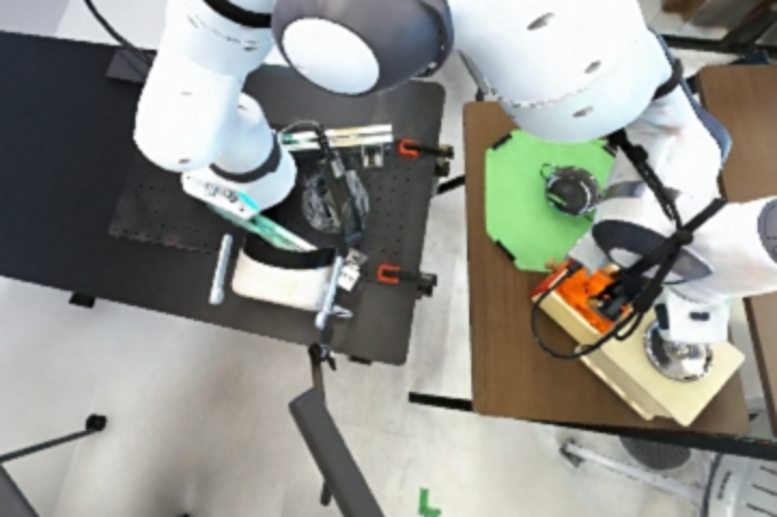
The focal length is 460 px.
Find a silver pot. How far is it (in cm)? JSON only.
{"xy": [588, 192], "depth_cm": 91.5}
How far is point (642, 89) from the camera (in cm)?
33.3
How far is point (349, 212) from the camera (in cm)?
87.6
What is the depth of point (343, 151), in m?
0.958
